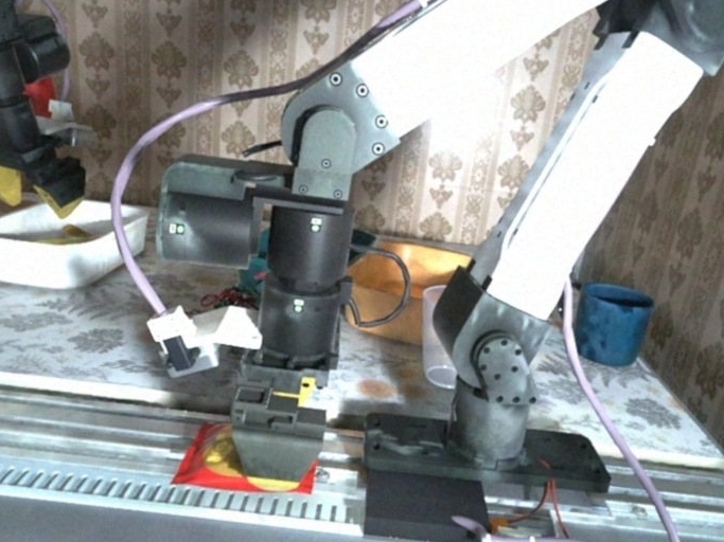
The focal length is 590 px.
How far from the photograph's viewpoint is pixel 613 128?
39.3 centimetres

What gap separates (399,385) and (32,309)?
1.471 feet

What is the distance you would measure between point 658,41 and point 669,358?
1.865ft

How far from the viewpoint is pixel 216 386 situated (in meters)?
0.591

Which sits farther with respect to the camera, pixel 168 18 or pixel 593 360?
pixel 168 18

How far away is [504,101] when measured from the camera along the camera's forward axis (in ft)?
3.807

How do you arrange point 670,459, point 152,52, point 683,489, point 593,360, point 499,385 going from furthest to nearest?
point 152,52, point 593,360, point 670,459, point 683,489, point 499,385

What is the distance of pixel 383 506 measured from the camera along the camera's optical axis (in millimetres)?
424

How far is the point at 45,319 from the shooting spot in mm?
695

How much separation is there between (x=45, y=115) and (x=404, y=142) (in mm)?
652

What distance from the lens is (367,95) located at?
14.13 inches

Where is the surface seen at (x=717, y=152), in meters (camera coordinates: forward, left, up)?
(0.761, -0.461, 0.153)

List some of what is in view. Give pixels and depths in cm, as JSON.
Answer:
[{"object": "dark blue mug", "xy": [600, 338], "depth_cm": 72.5}]

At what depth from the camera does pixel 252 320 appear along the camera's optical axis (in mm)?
445

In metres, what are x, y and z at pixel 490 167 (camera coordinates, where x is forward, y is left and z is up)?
(1.200, -0.261, 0.209)

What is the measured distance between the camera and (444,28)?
14.21 inches

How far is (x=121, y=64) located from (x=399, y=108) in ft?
3.281

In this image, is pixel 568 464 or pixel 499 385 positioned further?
pixel 568 464
